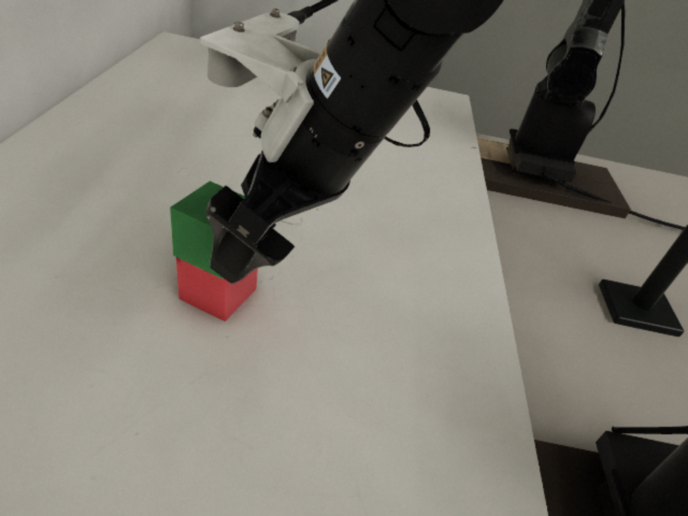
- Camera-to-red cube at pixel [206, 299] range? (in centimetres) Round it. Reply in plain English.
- Around 43 cm.
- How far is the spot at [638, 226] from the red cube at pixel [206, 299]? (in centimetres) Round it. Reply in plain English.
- Roughly 66 cm.
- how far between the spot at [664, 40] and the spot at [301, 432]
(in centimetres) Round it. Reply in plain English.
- That's roughly 119 cm.
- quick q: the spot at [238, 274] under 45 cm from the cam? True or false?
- True.
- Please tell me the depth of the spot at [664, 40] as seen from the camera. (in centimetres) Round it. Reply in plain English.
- 109 cm or so.
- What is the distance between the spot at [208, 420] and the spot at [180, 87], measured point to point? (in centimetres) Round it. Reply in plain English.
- They're about 59 cm apart.
